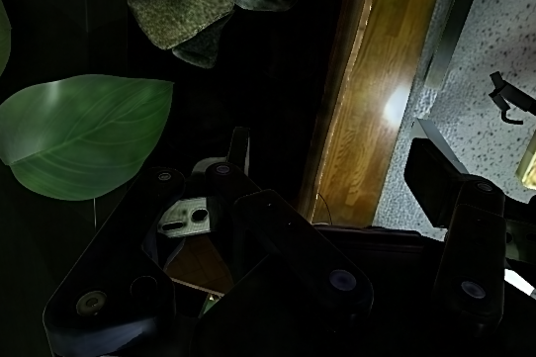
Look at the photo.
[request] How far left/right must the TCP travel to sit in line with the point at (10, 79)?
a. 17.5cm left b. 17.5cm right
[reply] a
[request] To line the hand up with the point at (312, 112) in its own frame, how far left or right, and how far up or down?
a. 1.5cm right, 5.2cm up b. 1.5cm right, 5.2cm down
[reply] b
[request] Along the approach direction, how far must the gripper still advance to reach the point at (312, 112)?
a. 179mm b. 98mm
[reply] a
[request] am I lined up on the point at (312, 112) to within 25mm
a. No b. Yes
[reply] a
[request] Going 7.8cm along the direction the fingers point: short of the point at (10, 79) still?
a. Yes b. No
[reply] b
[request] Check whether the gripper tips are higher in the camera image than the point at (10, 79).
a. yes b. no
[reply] b
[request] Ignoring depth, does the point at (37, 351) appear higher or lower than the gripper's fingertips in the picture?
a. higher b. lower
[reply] b
